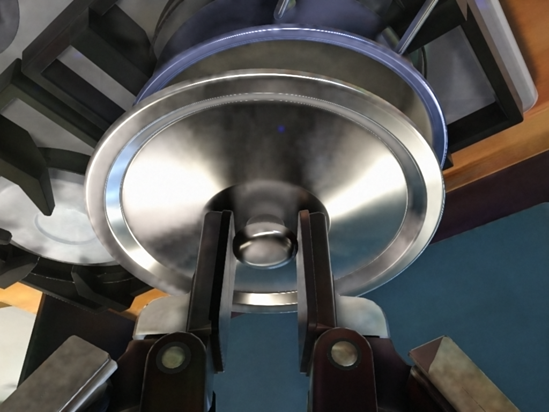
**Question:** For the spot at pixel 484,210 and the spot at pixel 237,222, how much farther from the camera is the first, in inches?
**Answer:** Estimated 4.3 inches.

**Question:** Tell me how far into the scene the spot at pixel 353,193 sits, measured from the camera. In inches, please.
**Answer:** Depth: 5.0 inches.

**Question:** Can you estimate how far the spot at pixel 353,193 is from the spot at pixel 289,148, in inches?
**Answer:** roughly 0.9 inches

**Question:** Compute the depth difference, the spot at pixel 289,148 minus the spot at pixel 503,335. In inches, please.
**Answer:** Just about -2.2 inches.

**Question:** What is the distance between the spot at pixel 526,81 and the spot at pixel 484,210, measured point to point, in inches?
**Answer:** Around 3.0 inches, point to point.

